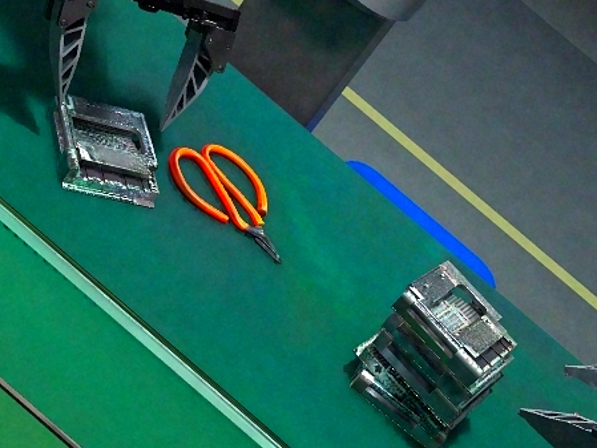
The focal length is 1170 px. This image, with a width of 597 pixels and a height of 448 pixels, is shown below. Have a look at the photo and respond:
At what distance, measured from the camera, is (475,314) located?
87.2 centimetres

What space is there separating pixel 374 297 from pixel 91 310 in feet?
1.174

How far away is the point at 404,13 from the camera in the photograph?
41.07 inches

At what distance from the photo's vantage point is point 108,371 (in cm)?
62.5

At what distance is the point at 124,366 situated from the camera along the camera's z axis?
63.4 centimetres

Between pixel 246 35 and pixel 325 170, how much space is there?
16.0 centimetres

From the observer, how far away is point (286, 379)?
832mm

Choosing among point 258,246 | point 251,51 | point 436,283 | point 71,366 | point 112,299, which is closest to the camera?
point 71,366

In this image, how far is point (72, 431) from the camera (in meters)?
0.585

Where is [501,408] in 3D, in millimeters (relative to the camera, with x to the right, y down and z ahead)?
(166, 151, 951)

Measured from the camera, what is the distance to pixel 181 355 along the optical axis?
792 millimetres

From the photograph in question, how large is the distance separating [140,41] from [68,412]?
0.505m

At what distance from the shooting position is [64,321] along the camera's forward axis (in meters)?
0.632

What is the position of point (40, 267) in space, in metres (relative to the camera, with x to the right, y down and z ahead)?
(-0.143, 0.024, 0.649)

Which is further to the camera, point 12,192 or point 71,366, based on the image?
point 12,192

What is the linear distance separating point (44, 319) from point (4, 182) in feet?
0.700

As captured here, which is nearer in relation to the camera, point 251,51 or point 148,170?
point 148,170
